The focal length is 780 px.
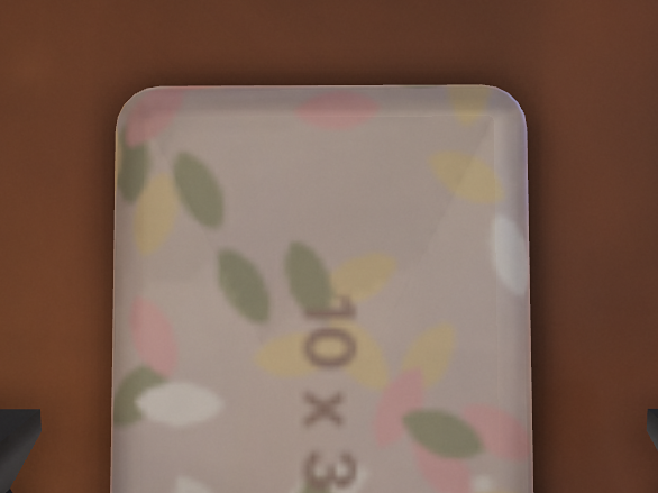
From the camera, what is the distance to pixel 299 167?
109 mm

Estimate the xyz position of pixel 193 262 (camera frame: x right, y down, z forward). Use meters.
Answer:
(-0.019, 0.002, 0.109)

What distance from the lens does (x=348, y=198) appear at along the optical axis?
10.9 centimetres

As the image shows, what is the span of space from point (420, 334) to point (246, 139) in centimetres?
3.7

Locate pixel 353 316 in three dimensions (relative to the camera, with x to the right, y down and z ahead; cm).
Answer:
(0.3, 1.0, 10.8)

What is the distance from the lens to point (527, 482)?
108 millimetres

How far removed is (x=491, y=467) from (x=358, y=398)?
0.021 m

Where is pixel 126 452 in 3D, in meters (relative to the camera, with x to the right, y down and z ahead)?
(-0.028, 0.028, 0.110)

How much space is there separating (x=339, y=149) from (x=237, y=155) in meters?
0.014

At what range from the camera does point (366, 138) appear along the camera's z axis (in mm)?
109

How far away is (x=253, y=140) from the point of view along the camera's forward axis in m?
0.110

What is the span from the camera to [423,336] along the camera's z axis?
4.24 inches

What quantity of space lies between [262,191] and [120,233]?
0.021m

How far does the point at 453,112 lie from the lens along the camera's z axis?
0.109 meters

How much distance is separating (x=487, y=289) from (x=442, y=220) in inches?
0.45

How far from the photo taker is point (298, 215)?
0.358 feet

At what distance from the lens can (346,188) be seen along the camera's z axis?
10.9 centimetres
